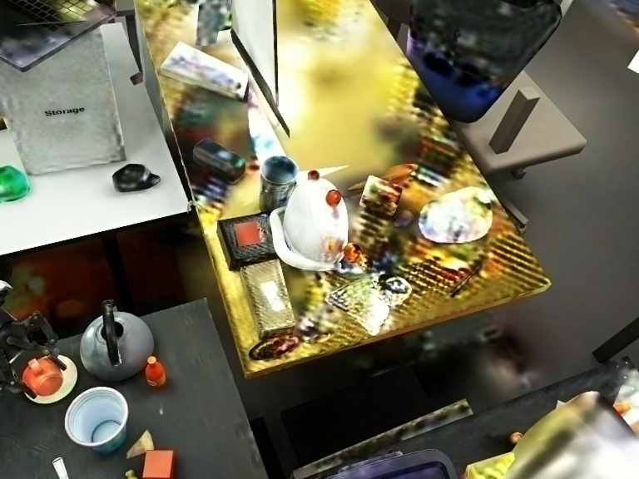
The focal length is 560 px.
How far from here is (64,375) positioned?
1080 mm

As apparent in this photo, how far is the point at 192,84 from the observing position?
5.134 feet

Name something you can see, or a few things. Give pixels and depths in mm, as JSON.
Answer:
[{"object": "small box", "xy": [269, 299], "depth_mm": 1165}, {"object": "blue cup", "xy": [86, 423], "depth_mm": 997}, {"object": "grey kettle", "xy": [125, 335], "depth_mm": 1049}, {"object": "small black gadget", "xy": [123, 176], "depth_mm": 1412}, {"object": "orange-red cup", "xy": [33, 377], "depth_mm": 917}]

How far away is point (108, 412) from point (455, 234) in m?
0.870

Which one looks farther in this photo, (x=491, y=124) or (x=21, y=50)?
(x=491, y=124)

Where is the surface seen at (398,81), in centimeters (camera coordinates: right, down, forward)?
(24.1, -48.5, 171.3)

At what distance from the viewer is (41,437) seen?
1.013 meters

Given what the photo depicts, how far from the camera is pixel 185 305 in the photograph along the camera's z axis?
1.204m

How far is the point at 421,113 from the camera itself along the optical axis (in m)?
1.642

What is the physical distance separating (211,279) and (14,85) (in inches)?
40.82

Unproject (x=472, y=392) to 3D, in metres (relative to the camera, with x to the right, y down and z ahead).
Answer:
(0.544, 0.544, 1.996)

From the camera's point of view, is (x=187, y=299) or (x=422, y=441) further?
(x=187, y=299)

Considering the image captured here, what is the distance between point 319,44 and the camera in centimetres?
176.3

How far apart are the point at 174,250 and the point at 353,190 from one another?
99.0 cm

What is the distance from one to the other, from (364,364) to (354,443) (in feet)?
0.977

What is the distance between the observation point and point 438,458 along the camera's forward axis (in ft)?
3.059

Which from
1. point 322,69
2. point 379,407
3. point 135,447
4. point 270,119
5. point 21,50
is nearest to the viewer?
point 135,447

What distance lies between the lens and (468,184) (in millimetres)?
1502
